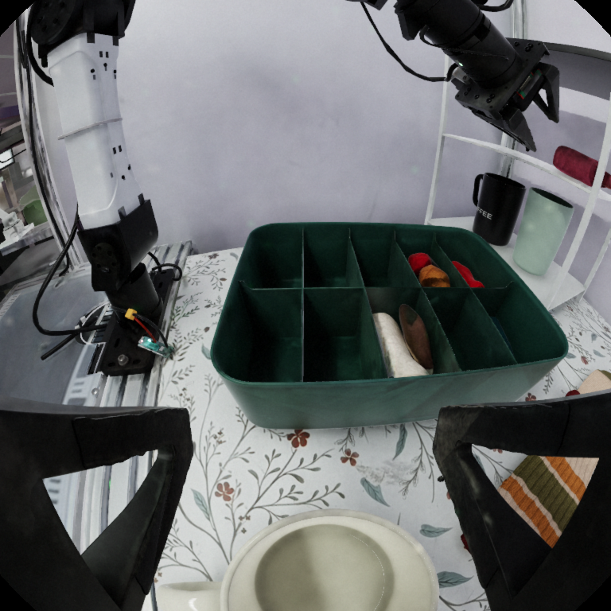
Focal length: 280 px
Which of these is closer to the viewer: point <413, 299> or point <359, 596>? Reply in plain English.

In the comparison between point <413, 299> and point <359, 596>, the closer to the camera is point <359, 596>.

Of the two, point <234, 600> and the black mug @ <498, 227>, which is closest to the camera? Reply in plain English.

Comparing how far point <234, 600> and the black mug @ <498, 227> are from the camera, the nearer is point <234, 600>.

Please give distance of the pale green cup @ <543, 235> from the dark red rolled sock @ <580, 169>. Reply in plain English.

The distance from the pale green cup @ <543, 235> to the dark red rolled sock @ <580, 169> is 12.0 cm.

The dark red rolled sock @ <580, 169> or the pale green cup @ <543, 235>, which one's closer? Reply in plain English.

Of the pale green cup @ <543, 235> and the dark red rolled sock @ <580, 169>, nearest the camera position is the dark red rolled sock.

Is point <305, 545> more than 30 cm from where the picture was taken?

no

